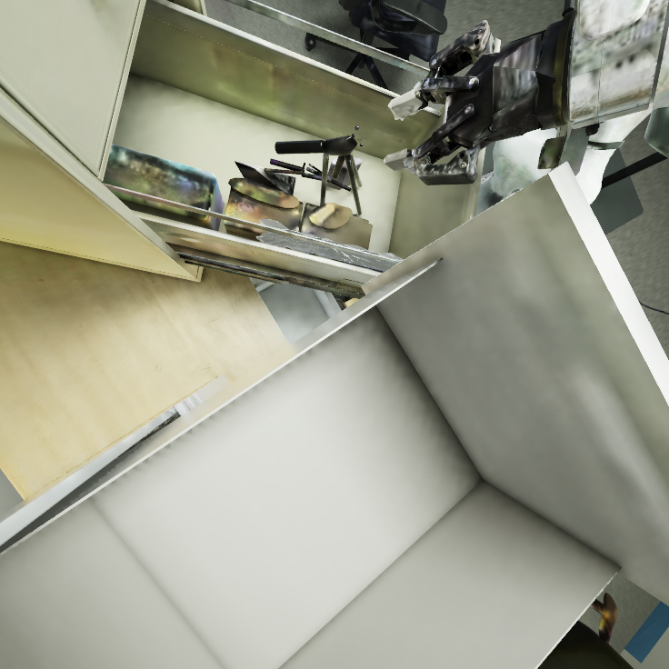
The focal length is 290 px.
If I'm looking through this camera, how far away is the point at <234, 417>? 380 mm
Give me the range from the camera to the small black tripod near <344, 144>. 412 mm
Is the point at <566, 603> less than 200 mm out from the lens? No
